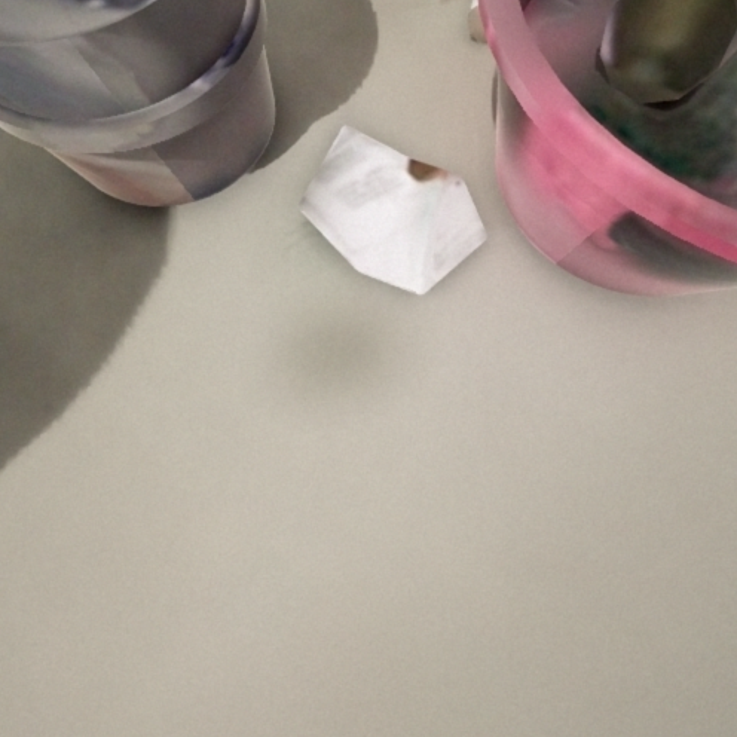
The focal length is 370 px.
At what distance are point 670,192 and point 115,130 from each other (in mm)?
139

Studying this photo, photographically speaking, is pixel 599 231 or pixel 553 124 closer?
pixel 553 124

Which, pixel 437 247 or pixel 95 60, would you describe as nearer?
pixel 95 60

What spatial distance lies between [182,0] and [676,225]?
0.410 ft

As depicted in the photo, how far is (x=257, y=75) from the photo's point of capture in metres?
0.122

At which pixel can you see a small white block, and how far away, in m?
(424, 222), 0.132 m

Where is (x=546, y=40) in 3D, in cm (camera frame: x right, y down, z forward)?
(5.5, -10.3, 10.5)

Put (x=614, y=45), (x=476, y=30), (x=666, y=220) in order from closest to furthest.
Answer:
(x=666, y=220) < (x=614, y=45) < (x=476, y=30)

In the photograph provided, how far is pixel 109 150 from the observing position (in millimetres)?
107

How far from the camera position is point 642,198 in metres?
0.068

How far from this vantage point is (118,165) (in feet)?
0.388

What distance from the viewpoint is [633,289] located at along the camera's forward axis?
122 mm

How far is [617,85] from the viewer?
96 millimetres

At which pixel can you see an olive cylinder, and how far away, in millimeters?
(731,2), 70 millimeters

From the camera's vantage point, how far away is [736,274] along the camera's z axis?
0.285 feet

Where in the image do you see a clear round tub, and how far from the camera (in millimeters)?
(18, 46), 80 millimeters

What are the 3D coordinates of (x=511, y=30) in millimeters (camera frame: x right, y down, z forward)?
(32, -76, 76)

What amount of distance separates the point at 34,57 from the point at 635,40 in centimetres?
14.6

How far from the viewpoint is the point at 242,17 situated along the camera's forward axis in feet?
0.350

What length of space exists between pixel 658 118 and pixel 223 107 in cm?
13.0
